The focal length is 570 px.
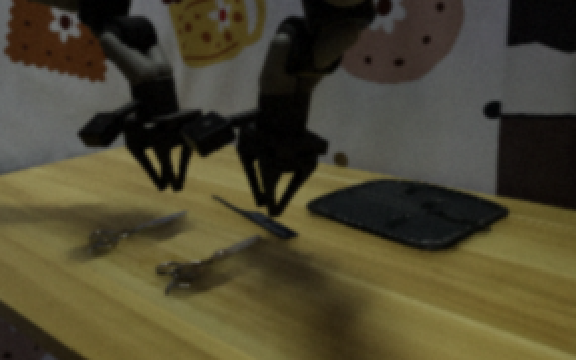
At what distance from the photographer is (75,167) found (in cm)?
103.3

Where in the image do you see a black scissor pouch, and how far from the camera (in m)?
[401,222], 0.739 m

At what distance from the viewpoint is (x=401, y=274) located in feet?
2.032

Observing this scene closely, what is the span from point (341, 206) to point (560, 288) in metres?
0.295

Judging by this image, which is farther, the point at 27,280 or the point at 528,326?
the point at 27,280

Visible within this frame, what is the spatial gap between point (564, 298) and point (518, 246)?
0.120 metres

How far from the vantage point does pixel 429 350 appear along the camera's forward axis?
1.606 feet

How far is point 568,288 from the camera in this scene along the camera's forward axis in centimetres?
58.8

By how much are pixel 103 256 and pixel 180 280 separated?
12.0 centimetres

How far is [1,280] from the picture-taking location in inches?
24.17

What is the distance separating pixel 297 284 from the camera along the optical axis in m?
0.600

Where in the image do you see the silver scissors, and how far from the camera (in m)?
(226, 254), 0.658 m

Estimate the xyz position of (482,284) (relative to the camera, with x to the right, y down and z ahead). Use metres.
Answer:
(0.195, 0.105, 0.597)

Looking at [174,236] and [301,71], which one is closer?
[301,71]

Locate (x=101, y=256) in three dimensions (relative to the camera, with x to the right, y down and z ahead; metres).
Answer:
(-0.221, 0.090, 0.670)

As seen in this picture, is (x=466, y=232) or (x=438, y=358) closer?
(x=438, y=358)

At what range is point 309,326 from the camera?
1.721ft

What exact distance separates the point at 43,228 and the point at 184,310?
31.3 cm

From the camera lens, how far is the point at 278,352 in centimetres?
48.7

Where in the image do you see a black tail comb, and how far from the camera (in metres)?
[268,224], 0.751 metres
